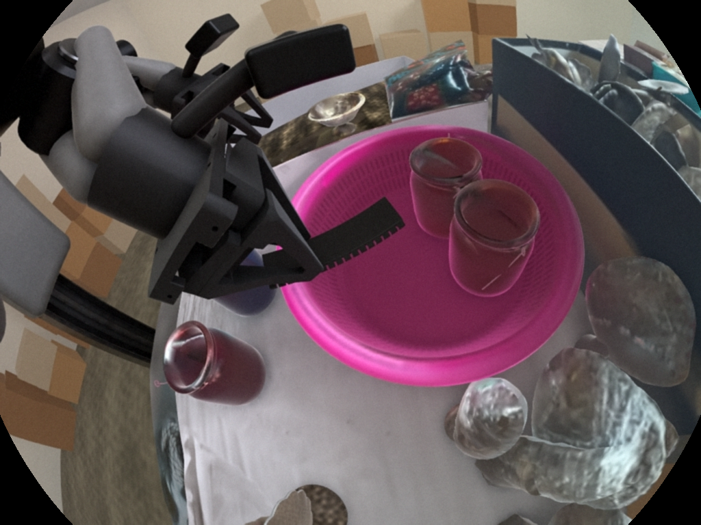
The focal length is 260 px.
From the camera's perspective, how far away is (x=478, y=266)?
0.21 m

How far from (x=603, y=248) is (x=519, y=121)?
0.599 ft

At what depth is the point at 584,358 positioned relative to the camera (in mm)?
109

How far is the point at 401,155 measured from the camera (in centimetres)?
32.6

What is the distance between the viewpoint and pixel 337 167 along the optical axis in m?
0.31

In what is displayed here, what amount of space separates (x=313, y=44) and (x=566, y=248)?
0.23 metres

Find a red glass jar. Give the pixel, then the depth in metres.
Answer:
(218, 361), 0.212 metres

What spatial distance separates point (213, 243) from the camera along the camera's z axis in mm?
90

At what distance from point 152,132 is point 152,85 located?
0.753 feet

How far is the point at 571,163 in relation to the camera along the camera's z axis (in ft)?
0.59

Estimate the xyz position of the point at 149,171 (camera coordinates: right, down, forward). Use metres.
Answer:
(-0.082, -0.037, 0.081)

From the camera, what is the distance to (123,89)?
6.4 cm

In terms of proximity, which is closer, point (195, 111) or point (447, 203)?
point (195, 111)

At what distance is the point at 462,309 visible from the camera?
0.26 meters

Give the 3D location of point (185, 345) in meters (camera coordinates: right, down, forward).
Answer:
(-0.182, 0.092, 0.241)

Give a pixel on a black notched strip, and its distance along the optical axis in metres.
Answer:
[360, 237], 0.187 metres

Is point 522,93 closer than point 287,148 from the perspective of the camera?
Yes

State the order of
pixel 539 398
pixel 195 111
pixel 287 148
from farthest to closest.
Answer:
pixel 287 148 > pixel 539 398 > pixel 195 111

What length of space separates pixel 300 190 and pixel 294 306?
0.14m

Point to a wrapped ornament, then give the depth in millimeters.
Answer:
(586, 392), 98 millimeters
